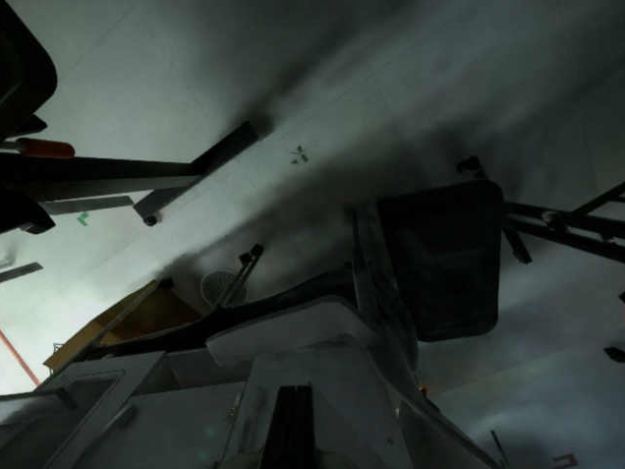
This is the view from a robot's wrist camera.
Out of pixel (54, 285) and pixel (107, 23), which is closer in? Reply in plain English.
Looks like pixel (107, 23).
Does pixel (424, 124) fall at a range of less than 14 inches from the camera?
no
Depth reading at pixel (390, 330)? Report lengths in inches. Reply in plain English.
Approximately 16.7 inches.
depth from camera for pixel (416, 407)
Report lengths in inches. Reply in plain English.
That's 8.9 inches.
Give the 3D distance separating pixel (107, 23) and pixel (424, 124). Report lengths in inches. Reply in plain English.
It comes to 46.9 inches.
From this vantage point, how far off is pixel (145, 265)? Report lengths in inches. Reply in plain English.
Estimated at 40.0 inches.
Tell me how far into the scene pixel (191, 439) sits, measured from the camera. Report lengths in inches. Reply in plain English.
Around 12.6 inches.
